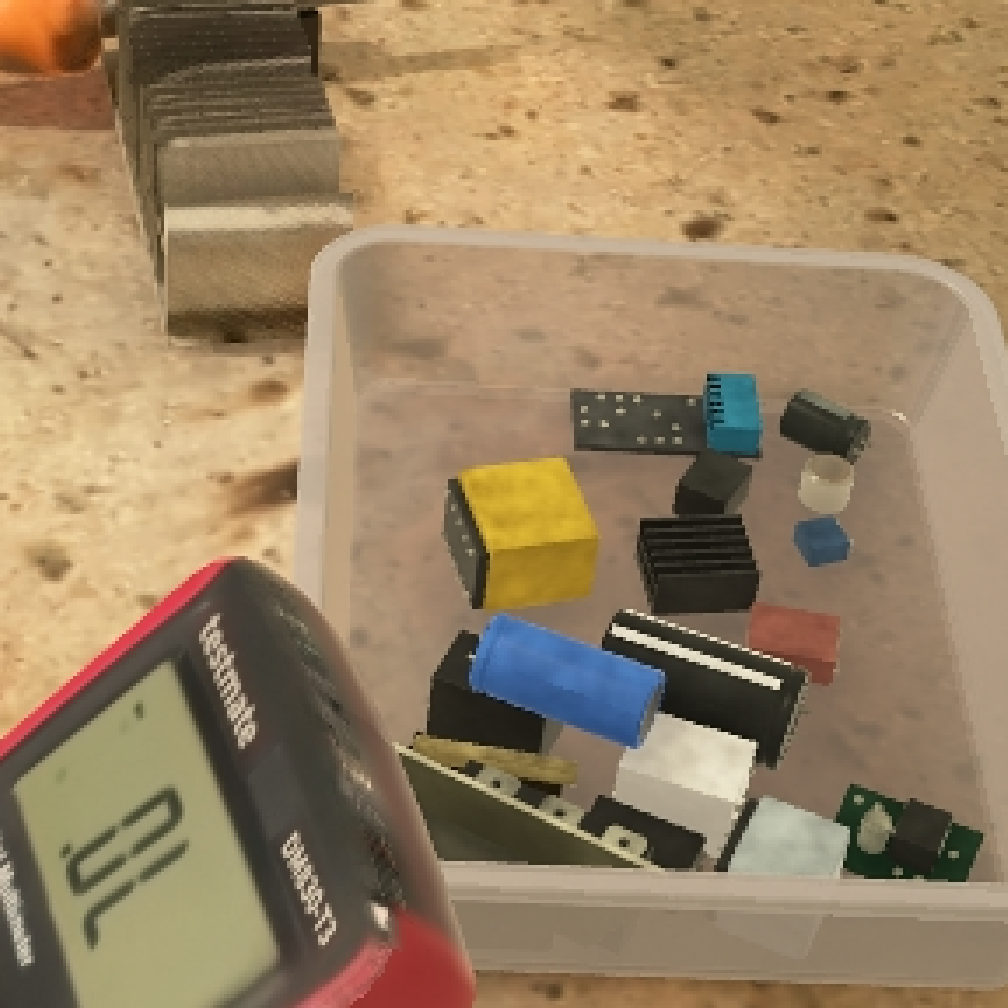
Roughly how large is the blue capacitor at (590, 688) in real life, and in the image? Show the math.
Real size: about 4.0 cm
Edges: (476, 647), (657, 713)
Size in the image = sqrt((657 - 476)^2 + (713 - 647)^2) = 193 px
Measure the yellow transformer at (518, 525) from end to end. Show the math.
Real size: about 3.3 cm
Edges: (511, 463), (528, 605)
Size in the image = sqrt((528 - 511)^2 + (605 - 463)^2) = 143 px
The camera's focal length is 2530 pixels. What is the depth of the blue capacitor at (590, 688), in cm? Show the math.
Distance from the camera = focal length * real size / size in the image = 2530 * 4.0 / 193 = 52.4 cm
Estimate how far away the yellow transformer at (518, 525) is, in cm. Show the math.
Distance from the camera = focal length * real size / size in the image = 2530 * 3.3 / 143 = 58.4 cm
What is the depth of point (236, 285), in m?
0.625
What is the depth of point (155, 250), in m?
0.639
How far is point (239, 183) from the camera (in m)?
0.626
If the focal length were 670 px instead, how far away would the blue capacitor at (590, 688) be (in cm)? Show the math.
Distance from the camera = focal length * real size / size in the image = 670 * 4.0 / 193 = 13.9 cm
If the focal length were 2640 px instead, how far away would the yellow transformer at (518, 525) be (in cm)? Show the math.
Distance from the camera = focal length * real size / size in the image = 2640 * 3.3 / 143 = 60.9 cm
